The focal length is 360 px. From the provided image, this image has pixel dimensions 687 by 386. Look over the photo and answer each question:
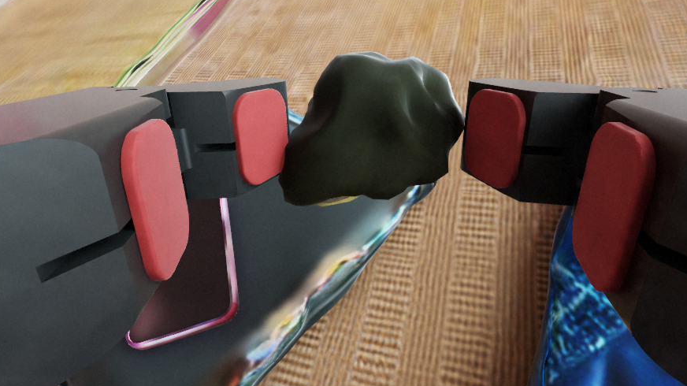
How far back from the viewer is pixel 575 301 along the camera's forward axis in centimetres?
19.5

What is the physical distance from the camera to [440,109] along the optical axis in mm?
154

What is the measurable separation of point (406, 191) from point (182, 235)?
0.741 feet

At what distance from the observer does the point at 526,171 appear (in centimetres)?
12.1

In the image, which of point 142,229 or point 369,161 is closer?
point 142,229

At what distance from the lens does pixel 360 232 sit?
0.910 ft

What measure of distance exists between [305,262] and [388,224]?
6.9 cm

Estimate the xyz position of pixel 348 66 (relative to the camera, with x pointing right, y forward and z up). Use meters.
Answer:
(0.002, 0.145, 0.051)

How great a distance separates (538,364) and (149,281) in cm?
19.6

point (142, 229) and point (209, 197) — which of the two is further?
point (209, 197)

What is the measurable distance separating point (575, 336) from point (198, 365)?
230mm

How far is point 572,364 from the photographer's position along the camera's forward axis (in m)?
0.177

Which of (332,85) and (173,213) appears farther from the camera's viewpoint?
(332,85)

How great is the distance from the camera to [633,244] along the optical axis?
6.6cm

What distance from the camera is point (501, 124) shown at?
12.4 cm

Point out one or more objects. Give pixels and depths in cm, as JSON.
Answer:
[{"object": "dark crumpled cloth", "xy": [353, 104], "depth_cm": 13.8}]

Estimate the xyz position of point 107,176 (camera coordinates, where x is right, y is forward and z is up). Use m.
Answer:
(-0.041, 0.065, 0.003)

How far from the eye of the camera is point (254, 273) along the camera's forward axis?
284 mm
